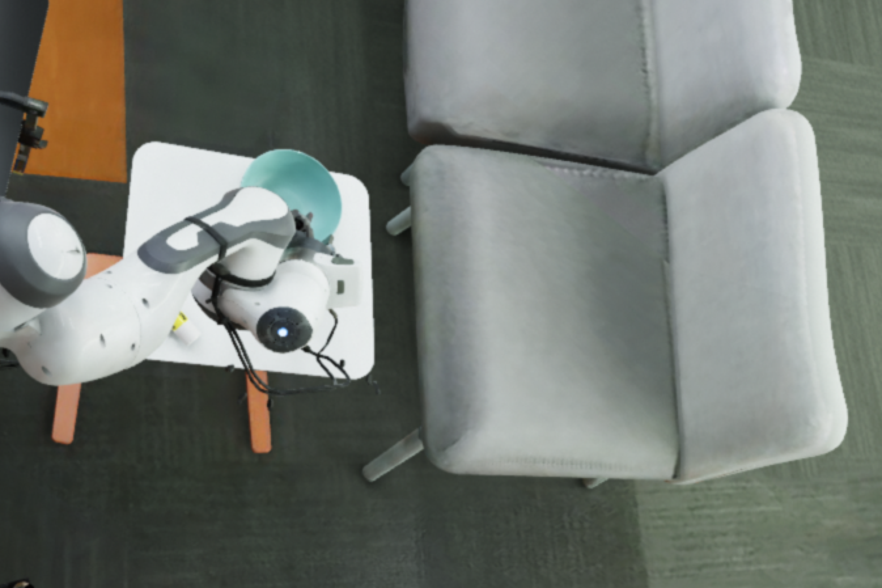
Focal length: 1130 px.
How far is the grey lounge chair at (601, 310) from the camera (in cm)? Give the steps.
Real size ~ 75.9 cm
Edge pixels: (416, 330), (826, 286)
Size in pixels = sqrt((826 - 416)**2 + (330 - 286)**2) = 412 px
Depth = focal length * real size / size in pixels = 1130 * 75.9 / 412 = 208.2 cm
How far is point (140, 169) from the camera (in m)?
1.78
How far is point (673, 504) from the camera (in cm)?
279.7
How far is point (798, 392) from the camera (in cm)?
203.6
